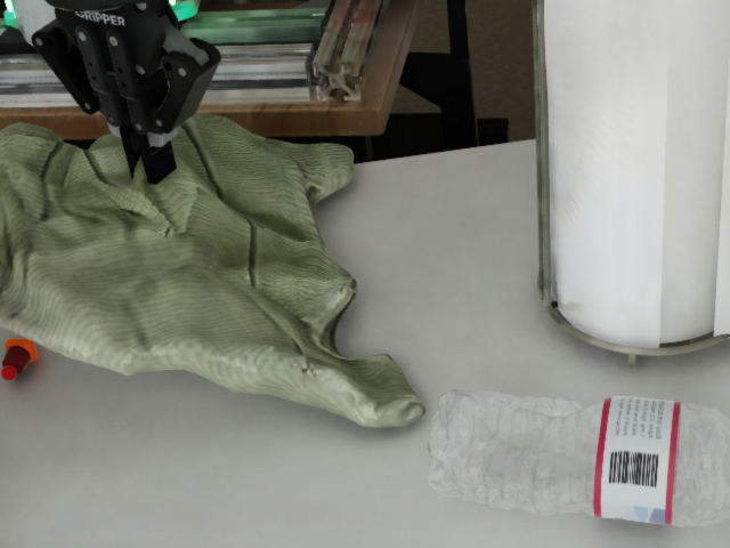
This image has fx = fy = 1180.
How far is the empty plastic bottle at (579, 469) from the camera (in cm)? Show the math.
Actual span ~ 5.4 cm
Edge pixels: (576, 512), (584, 406)
Apparent span = sqrt((584 - 576)**2 + (512 - 406)**2) = 106 px
Distance = focal length * actual span / apparent span = 1180 * 5.4 / 106 = 60.1 cm
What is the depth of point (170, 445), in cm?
70.1
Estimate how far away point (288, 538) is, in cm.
63.5
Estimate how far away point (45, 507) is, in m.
0.673
